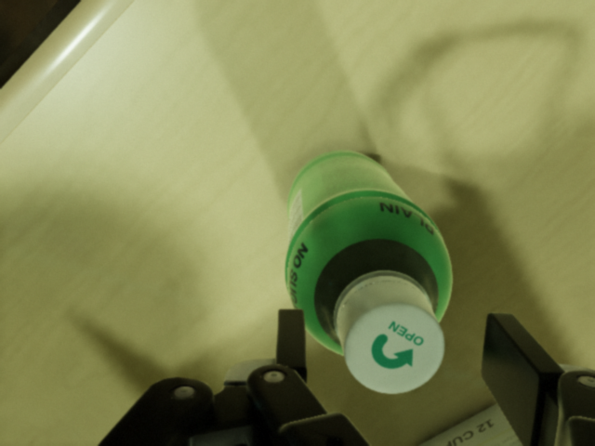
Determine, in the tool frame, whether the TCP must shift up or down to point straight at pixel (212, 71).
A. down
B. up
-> B. up
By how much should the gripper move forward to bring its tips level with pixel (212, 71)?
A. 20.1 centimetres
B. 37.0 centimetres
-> A. 20.1 centimetres
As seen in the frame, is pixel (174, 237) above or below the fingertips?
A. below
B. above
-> B. above
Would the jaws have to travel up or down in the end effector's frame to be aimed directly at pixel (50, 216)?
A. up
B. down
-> B. down
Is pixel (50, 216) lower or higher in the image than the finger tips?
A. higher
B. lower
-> A. higher
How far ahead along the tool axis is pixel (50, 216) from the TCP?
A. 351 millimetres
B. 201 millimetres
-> B. 201 millimetres
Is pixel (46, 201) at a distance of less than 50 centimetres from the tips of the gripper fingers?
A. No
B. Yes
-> B. Yes
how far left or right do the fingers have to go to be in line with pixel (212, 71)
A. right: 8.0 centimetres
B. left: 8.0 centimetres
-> B. left: 8.0 centimetres
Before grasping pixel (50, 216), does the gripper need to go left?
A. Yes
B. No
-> A. Yes
